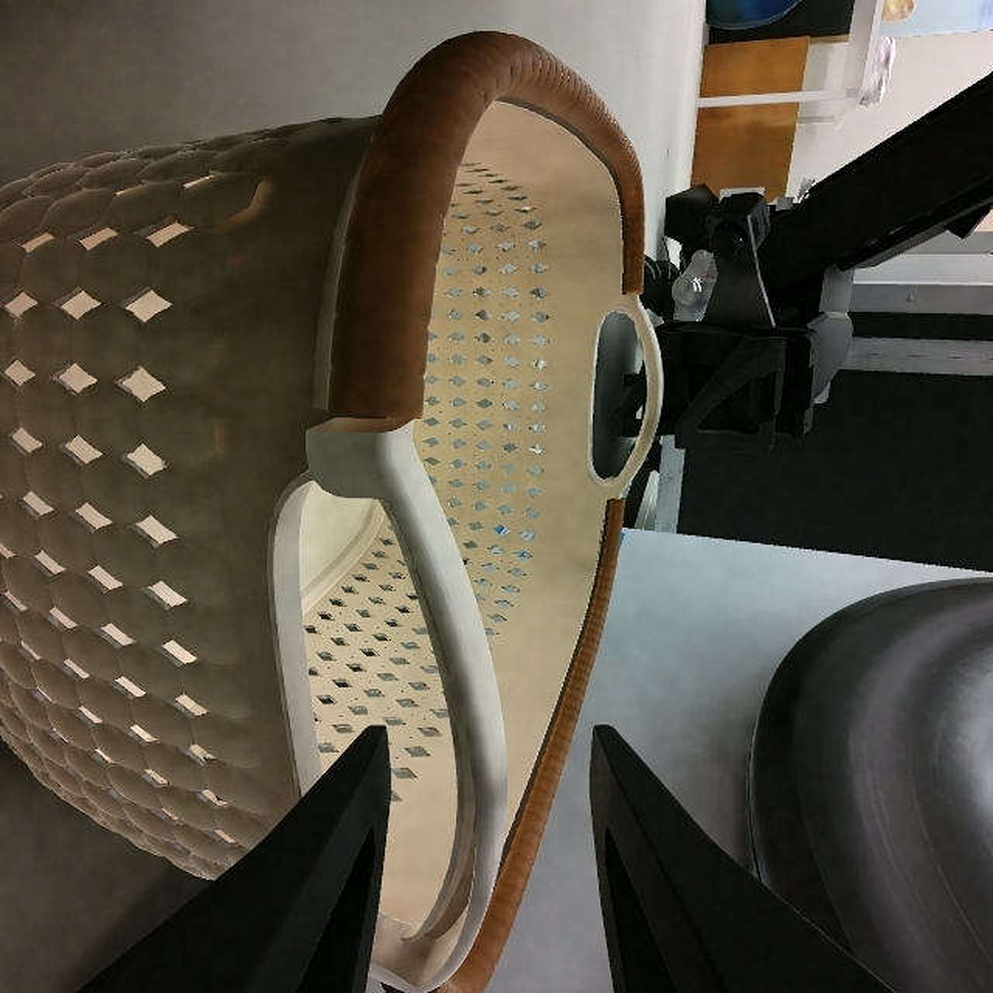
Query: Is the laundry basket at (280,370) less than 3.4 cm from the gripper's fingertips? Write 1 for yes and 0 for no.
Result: 0
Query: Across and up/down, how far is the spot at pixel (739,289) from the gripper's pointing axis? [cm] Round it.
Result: 15 cm to the right, 4 cm up
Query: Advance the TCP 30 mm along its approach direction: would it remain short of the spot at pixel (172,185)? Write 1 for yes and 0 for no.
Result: 1
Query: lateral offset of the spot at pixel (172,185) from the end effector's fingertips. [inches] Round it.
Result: 2 in to the left
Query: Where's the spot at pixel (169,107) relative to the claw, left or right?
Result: left
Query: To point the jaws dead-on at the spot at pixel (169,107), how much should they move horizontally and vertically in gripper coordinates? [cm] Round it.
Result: 11 cm to the left, 12 cm up
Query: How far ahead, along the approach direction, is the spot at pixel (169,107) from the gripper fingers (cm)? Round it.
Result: 18 cm
